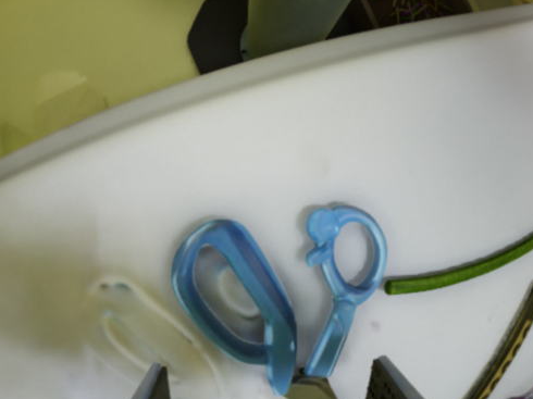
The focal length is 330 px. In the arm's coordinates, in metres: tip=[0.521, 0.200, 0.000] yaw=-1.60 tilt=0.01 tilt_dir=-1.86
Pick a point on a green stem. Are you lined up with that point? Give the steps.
Green stem: pixel (453, 278)
Where the gripper would land: (268, 367)
Offset right in the picture ≈ 0.092 m
Offset up in the picture ≈ 0.035 m
Picture right, in the arm's axes = (cos(yaw), sin(yaw)) = (cos(-1.60), sin(-1.60)) = (-0.029, -1.000)
Picture up, in the arm's axes = (-sin(yaw), cos(yaw)) = (1.000, -0.029)
Move = offset right · picture right + offset up · picture up = 0.092 · (-0.029, -1.000) + 0.035 · (1.000, -0.029) = (0.032, -0.093) m
Goal = tip + move = (0.521, 0.200) + (0.032, -0.093) = (0.553, 0.107) m
Length of the move = √(0.032² + (-0.093)²) = 0.098 m
Lined up (within 0.02 m)? 0.098 ≥ 0.02, so no
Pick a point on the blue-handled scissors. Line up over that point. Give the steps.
Blue-handled scissors: pixel (282, 326)
Where the gripper would land: (268, 367)
Offset right in the picture ≈ 0.005 m
Offset up in the picture ≈ 0.022 m
Picture right, in the arm's axes = (cos(yaw), sin(yaw)) = (cos(-1.60), sin(-1.60)) = (-0.029, -1.000)
Picture up, in the arm's axes = (-sin(yaw), cos(yaw)) = (1.000, -0.029)
Move = offset right · picture right + offset up · picture up = 0.005 · (-0.029, -1.000) + 0.022 · (1.000, -0.029) = (0.022, -0.006) m
Goal = tip + move = (0.521, 0.200) + (0.022, -0.006) = (0.543, 0.194) m
Length of the move = √(0.022² + (-0.006)²) = 0.023 m
Lined up before moving (within 0.02 m)? 0.023 ≥ 0.02, so no
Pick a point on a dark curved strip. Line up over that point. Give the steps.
Dark curved strip: pixel (519, 329)
Where the gripper would land: (268, 367)
Offset right in the picture ≈ 0.161 m
Offset up in the picture ≈ -0.012 m, after correcting for the viewing angle (in raw pixels, the point is above the landing spot)
Picture right, in the arm's axes = (cos(yaw), sin(yaw)) = (cos(-1.60), sin(-1.60)) = (-0.029, -1.000)
Picture up, in the arm's axes = (-sin(yaw), cos(yaw)) = (1.000, -0.029)
Move = offset right · picture right + offset up · picture up = 0.161 · (-0.029, -1.000) + (-0.012) · (1.000, -0.029) = (-0.017, -0.161) m
Goal = tip + move = (0.521, 0.200) + (-0.017, -0.161) = (0.504, 0.039) m
Length of the move = √((-0.017)² + (-0.161)²) = 0.162 m
Lined up before moving (within 0.02 m)? 0.162 ≥ 0.02, so no
